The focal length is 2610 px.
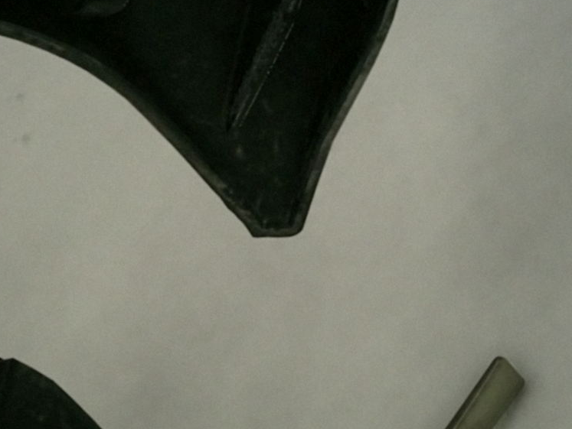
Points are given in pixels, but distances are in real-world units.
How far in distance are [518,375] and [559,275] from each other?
0.03 metres

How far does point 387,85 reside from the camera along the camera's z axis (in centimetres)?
80.9

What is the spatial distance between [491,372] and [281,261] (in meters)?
0.12

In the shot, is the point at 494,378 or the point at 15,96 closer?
the point at 494,378

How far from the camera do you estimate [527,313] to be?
2.411 feet

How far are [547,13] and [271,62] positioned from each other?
253 mm

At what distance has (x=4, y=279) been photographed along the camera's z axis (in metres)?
0.90

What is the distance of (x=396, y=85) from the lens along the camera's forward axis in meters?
0.81

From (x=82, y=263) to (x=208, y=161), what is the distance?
0.32 metres

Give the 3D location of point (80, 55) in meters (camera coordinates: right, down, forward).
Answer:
(-0.040, -0.031, 0.514)

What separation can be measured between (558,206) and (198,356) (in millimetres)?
139

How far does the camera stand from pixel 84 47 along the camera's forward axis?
51.8 cm

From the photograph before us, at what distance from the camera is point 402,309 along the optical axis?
0.77m

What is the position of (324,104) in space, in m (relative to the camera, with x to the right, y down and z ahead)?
(0.008, -0.023, 0.557)

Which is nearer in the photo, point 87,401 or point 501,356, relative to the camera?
point 501,356

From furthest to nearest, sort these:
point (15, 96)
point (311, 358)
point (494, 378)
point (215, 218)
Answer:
point (15, 96) → point (215, 218) → point (311, 358) → point (494, 378)

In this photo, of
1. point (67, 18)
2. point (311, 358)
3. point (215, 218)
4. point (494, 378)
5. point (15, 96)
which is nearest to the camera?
point (67, 18)

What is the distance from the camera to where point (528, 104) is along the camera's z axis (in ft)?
2.51

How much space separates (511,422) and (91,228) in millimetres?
209

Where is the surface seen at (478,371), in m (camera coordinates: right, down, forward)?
(0.055, 0.044, 0.739)

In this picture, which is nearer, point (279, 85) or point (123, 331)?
point (279, 85)

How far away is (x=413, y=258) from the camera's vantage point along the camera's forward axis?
773 mm

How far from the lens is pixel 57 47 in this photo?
51.0cm
